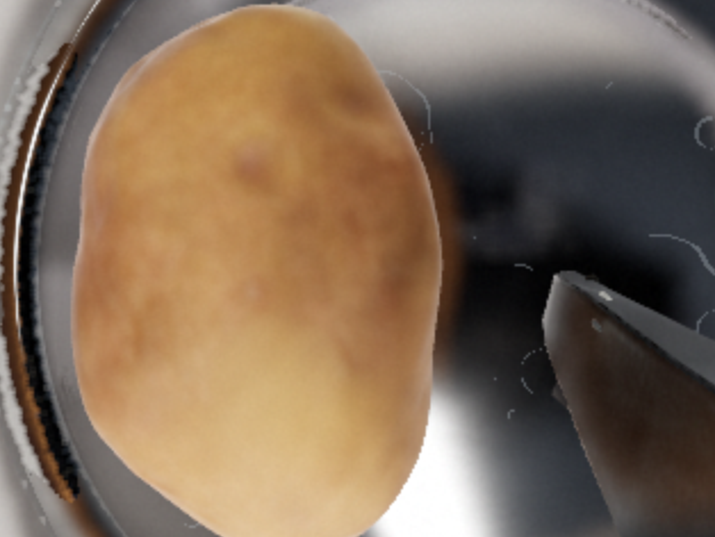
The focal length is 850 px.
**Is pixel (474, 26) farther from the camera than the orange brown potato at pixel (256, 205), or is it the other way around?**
The farther one is pixel (474, 26).

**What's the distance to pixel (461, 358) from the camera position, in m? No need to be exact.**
Somewhere near 0.17 metres.

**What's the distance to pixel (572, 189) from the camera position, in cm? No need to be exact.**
About 16 centimetres from the camera.

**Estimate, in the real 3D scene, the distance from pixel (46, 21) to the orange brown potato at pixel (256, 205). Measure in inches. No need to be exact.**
Close to 3 inches.

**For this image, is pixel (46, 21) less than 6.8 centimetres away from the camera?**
Nope.

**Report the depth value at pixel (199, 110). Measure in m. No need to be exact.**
Roughly 0.12 metres from the viewpoint.

